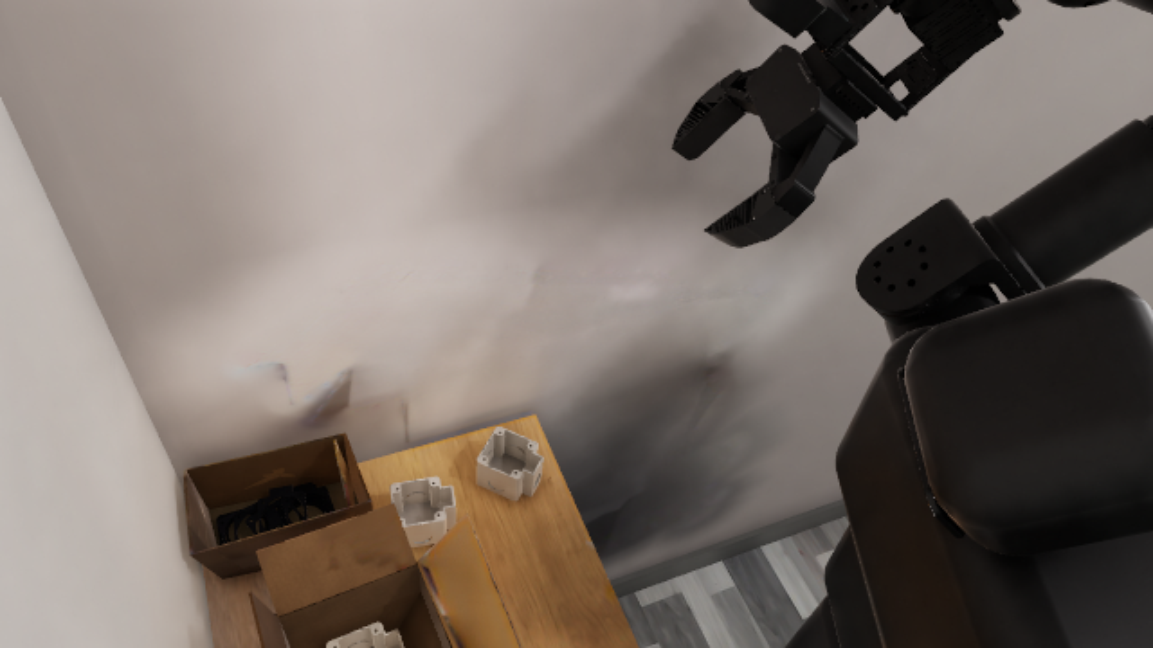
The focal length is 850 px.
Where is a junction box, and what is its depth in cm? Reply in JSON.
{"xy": [517, 474], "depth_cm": 97.3}
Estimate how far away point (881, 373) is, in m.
0.713
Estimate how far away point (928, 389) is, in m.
0.550
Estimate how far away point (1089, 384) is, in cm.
48.6
